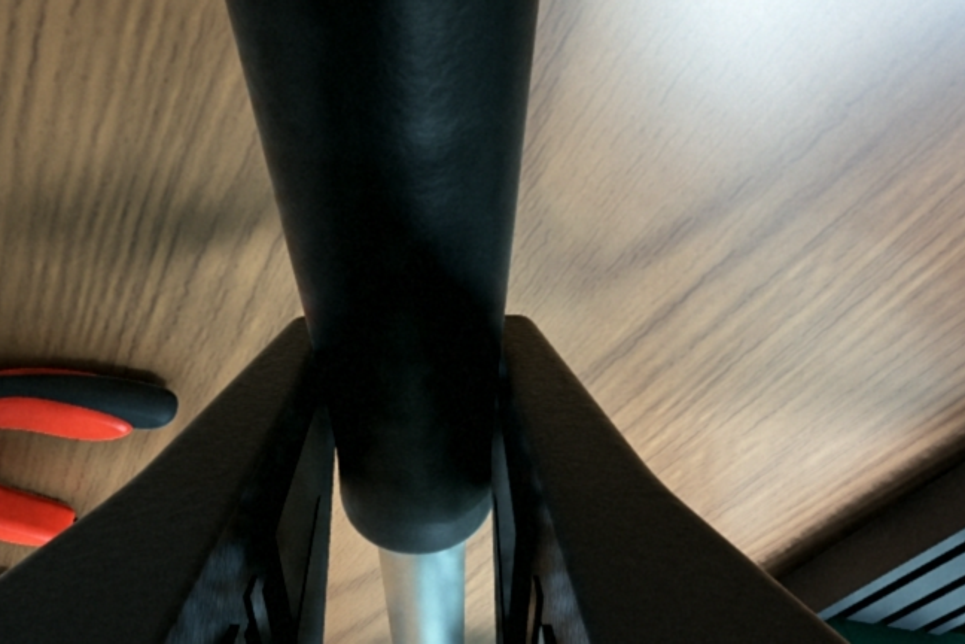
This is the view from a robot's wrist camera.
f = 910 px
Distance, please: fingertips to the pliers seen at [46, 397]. approx 0.183 m
